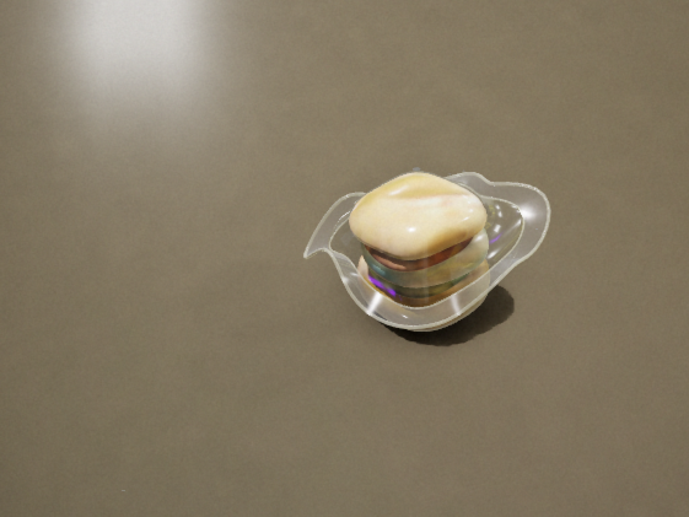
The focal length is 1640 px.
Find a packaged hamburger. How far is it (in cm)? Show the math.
Location: (397, 253)
Endpoints: (384, 182), (487, 293)
Size in pixels = sqrt((487 - 384)^2 + (293 - 182)^2) = 151 px
Actual size ≈ 3.0 cm
Distance from the camera = focal length * actual size / size in pixels = 1640 * 3.0 / 151 = 32.6 cm
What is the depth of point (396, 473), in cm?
30.3
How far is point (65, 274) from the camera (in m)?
0.345
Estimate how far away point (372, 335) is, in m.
0.330
